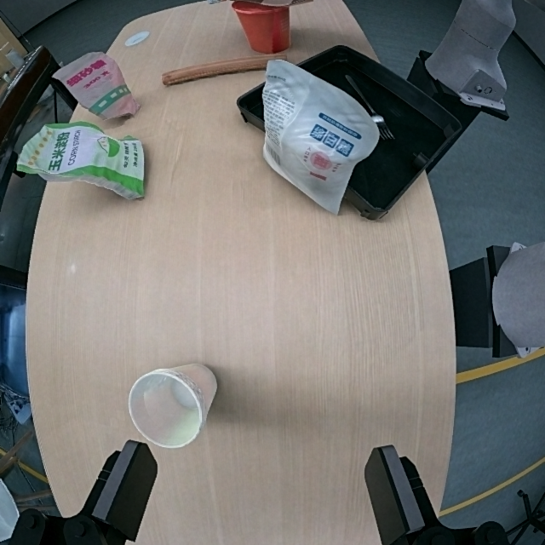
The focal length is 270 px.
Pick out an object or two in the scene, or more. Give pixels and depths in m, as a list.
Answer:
- brown wooden rolling pin (222,67): 0.390 m
- orange red bucket (271,29): 0.360 m
- silver fork (381,124): 0.364 m
- white bag (303,117): 0.232 m
- white paper cups (167,416): 0.245 m

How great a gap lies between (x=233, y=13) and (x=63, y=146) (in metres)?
0.60

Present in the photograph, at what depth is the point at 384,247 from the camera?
0.33 metres

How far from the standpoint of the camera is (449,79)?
1.201ft

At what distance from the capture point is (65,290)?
334 millimetres

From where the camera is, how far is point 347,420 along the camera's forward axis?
0.948 feet

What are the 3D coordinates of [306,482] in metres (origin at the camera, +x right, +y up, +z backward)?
(0.044, -0.274, -0.272)

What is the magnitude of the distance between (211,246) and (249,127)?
20.2 centimetres

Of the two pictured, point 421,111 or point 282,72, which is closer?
point 282,72

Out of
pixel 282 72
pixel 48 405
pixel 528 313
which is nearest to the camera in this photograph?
pixel 282 72

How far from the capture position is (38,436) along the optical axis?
0.28 meters

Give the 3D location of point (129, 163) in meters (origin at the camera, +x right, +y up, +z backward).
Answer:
(-0.208, 0.160, -0.330)

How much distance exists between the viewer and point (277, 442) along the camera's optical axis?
0.940 feet

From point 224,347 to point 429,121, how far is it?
50.2 centimetres

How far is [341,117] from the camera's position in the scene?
212 millimetres

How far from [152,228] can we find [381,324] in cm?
33.3

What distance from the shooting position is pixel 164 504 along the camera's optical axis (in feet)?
0.87

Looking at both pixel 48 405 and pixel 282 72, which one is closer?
pixel 282 72
